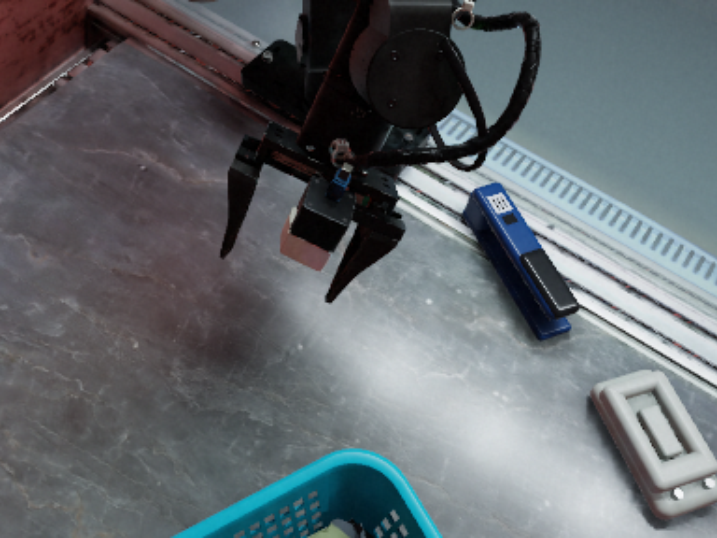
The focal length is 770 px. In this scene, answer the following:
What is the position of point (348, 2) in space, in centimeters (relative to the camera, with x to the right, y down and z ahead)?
(-0.9, -22.4, 64.5)

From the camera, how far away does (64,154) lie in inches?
29.28

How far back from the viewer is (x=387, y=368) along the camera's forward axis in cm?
65.3

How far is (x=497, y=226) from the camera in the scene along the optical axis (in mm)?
693

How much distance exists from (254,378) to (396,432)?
12.5cm

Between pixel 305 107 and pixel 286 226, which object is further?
pixel 305 107

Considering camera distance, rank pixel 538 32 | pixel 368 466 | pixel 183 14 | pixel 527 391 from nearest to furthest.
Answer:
pixel 538 32 < pixel 368 466 < pixel 527 391 < pixel 183 14

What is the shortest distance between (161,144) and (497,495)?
458 millimetres

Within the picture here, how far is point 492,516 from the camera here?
23.42 inches

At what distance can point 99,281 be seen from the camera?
0.671 meters

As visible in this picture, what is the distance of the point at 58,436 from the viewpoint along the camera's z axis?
23.37 inches

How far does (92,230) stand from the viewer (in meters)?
0.699

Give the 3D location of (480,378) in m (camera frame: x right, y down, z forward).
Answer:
(0.104, 0.093, 0.657)

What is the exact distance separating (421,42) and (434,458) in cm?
33.7

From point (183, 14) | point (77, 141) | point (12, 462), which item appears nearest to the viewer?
point (12, 462)

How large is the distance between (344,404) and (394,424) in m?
0.044

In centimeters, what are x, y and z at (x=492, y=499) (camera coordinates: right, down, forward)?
(10.4, 18.0, 60.2)

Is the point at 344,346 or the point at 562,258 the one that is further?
the point at 562,258

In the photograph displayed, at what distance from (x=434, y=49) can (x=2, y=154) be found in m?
0.498

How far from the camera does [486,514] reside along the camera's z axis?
23.43 inches

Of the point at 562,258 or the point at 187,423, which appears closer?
the point at 187,423

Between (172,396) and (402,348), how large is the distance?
0.198 meters

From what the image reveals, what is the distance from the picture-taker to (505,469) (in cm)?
61.6
